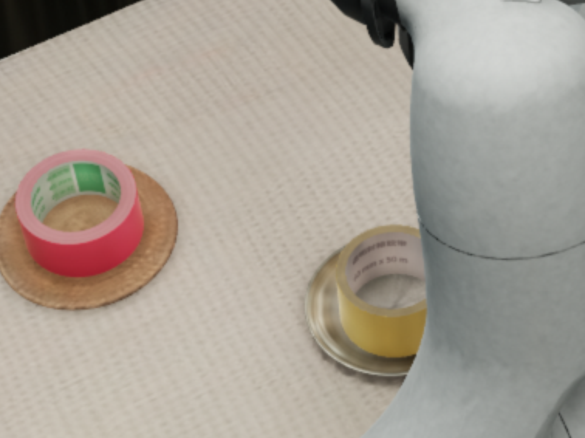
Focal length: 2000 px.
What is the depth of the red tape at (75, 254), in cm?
173.2
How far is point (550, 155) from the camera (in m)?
0.953
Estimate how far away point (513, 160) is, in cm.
95.2
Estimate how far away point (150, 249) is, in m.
1.682
